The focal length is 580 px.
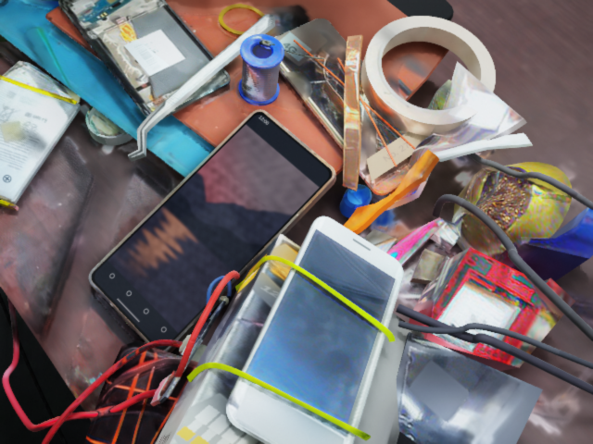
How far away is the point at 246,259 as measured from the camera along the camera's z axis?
1.269 ft

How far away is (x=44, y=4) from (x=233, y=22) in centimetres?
15.7

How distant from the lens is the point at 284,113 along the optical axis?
43.8cm

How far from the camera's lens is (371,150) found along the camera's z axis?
1.407 ft

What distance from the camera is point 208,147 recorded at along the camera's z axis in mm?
426

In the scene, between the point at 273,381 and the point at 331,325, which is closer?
the point at 273,381

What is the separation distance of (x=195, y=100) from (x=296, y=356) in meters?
0.215

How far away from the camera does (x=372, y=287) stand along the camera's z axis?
1.164ft

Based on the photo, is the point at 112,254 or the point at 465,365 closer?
the point at 465,365

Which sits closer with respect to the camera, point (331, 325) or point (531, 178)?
point (331, 325)

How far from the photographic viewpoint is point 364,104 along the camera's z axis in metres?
0.440

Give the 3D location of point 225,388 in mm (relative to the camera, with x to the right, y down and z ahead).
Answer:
(-36, 84, 291)

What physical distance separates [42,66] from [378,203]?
0.280m

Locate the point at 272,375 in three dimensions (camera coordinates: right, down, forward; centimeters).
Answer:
(-1.2, 7.8, 29.6)

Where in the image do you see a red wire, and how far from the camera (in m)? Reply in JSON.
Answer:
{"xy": [188, 351], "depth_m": 0.298}

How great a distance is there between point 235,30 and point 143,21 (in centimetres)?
7.3

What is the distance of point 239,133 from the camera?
1.354ft

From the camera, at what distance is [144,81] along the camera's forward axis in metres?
0.431

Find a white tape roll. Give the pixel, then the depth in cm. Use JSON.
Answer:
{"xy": [468, 51], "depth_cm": 46.3}
